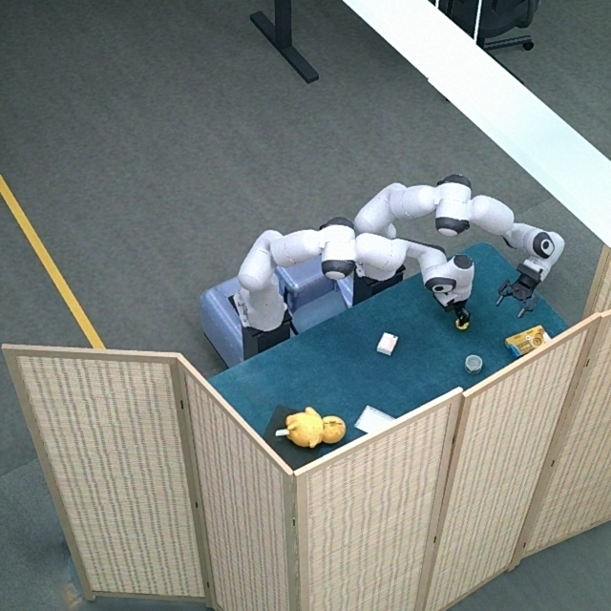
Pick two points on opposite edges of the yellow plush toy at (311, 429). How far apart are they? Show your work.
Physical span ~ 19.9 cm
Opposite edges: (286, 420), (339, 439)
Span in the image = sqrt((339 - 286)**2 + (439 - 420)**2) = 56 px
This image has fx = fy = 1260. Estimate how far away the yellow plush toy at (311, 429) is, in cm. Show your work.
Distance = focal length * physical span / span in the image = 1260 * 19.9 / 56 = 447.8 cm
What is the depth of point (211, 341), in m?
5.42
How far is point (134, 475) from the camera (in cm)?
406.7
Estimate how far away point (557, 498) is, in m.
4.59
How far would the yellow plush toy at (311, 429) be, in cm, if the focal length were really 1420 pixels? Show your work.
Distance = focal length * physical span / span in the image = 1420 * 19.9 / 56 = 504.6 cm
